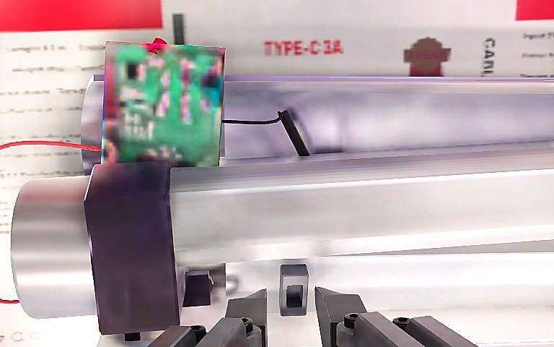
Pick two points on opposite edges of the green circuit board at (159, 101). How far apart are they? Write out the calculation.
Real span ≈ 4.2 cm
Opposite edges: (103, 99), (222, 105)
Apparent span = sqrt((222 - 103)^2 + (105 - 99)^2) = 119 px
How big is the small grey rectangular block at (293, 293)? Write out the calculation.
Real span ≈ 2.1 cm
Opposite edges: (293, 264), (293, 315)
Apparent span = 315 - 264 = 51 px
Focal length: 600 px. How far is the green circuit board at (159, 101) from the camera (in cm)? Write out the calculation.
Distance = focal length * real span / apparent span = 600 * 4.2 / 119 = 21.2 cm
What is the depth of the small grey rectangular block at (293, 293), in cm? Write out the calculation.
Distance = focal length * real span / apparent span = 600 * 2.1 / 51 = 24.7 cm
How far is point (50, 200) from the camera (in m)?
0.20
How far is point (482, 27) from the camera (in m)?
0.24
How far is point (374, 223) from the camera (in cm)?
19.8
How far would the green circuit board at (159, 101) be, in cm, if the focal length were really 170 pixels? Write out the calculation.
Distance = focal length * real span / apparent span = 170 * 4.2 / 119 = 6.0 cm
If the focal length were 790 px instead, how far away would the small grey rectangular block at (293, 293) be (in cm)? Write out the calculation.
Distance = focal length * real span / apparent span = 790 * 2.1 / 51 = 32.5 cm
